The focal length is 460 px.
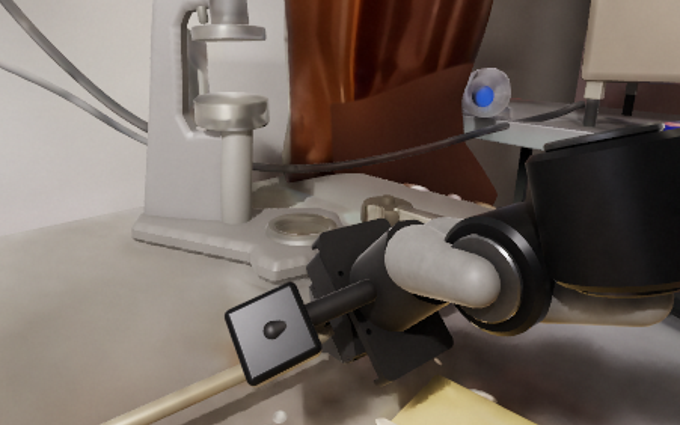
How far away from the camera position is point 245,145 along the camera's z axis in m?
0.623

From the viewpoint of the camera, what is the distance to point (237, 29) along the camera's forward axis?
0.562 m

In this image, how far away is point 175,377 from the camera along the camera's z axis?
40.5cm

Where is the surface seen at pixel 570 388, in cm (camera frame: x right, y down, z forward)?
(19.9, 14.9, 41.1)

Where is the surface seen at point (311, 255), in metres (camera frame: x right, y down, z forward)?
(-0.035, 0.050, 0.576)

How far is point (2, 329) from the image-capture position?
45.7 cm

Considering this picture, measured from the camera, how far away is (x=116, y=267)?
584mm

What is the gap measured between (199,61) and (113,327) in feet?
1.281

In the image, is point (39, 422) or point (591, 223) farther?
point (39, 422)

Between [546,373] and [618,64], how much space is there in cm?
59.2

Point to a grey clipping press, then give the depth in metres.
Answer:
(210, 214), 0.663 metres

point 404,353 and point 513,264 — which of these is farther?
point 404,353

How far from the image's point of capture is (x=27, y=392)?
38.3 cm

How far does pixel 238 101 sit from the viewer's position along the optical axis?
613mm

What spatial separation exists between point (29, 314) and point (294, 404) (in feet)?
0.968

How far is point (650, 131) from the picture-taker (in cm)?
16.9

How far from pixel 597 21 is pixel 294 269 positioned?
67.2cm

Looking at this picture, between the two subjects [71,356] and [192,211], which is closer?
[71,356]
